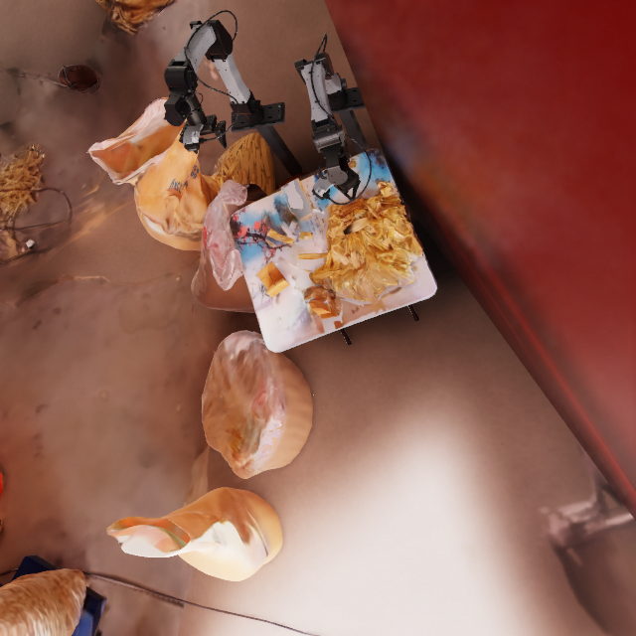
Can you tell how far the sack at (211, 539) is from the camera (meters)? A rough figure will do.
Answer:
1.9
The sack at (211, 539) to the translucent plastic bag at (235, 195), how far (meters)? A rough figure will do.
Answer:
1.2
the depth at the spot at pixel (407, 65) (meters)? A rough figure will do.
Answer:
1.2
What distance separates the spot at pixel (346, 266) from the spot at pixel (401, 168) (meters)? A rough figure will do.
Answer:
0.4
